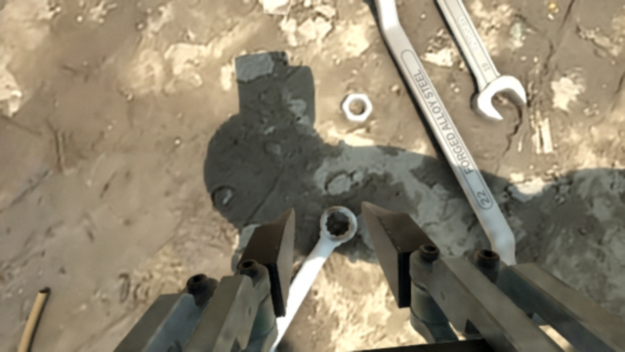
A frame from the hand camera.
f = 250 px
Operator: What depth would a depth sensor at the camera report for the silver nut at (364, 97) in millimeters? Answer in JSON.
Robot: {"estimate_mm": 189}
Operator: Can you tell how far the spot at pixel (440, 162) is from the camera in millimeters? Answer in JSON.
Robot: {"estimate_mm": 193}
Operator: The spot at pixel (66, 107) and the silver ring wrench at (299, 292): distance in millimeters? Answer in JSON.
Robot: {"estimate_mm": 242}
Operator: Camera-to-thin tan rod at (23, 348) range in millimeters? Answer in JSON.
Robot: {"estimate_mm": 190}
